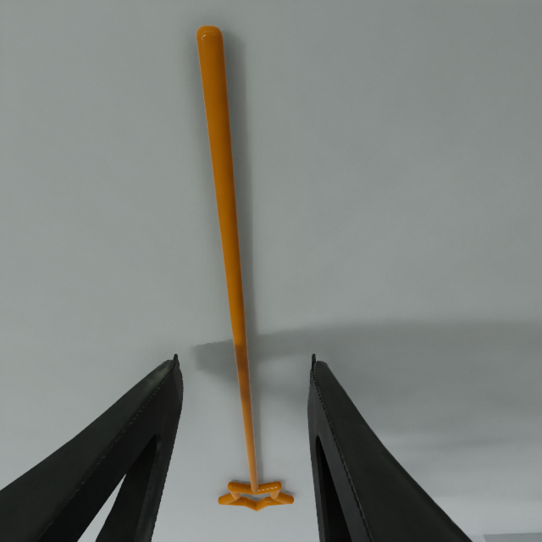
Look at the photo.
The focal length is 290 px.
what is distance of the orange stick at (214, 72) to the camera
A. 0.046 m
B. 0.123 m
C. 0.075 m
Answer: A
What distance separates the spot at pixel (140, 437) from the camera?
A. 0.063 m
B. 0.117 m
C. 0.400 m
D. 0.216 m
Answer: A
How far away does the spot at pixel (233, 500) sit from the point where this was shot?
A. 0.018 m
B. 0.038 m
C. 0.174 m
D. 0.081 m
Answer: C
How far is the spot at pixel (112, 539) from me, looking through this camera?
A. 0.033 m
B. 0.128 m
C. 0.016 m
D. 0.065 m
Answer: D
